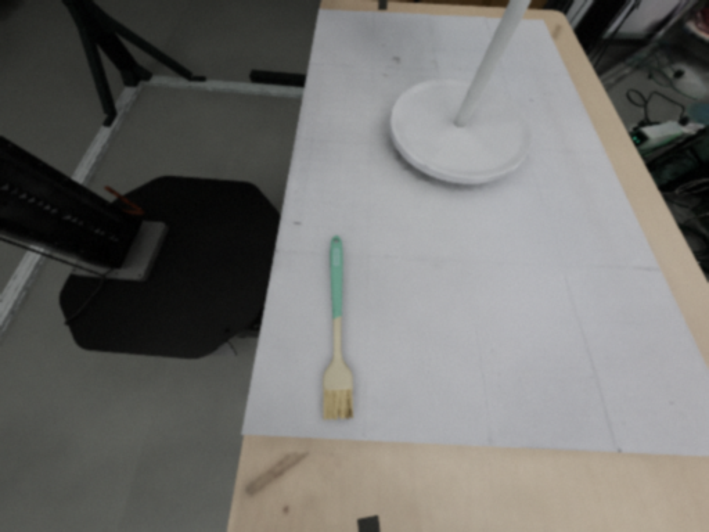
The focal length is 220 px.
1. I want to know how far the white hanging stand @ (436, 140) is from the green-handled kitchen utensil @ (339, 388). (in metres) Reply in plain English.
Around 0.345 metres, point to point.
2. How far is the point at (294, 421) from the point at (549, 71) (metres)? Reply in plain English.
roughly 0.716 metres
3. Give the depth of the point at (263, 467) relative to the camera. (in metres) Reply in plain English.
Looks like 0.227 metres.
4. How far away does the point at (298, 427) sit from the point where this was shot (metres)? Reply in plain English.
The camera is 0.222 metres from the point at (298, 427).
5. How far is the white hanging stand @ (436, 140) from me, looking through this camera (metres)? Reply in plain English.
It's about 0.321 metres away.
6. Checking: how far is the green-handled kitchen utensil @ (339, 388) from my camera right now (metres)? Reply in plain English.
Somewhere near 0.228 metres.
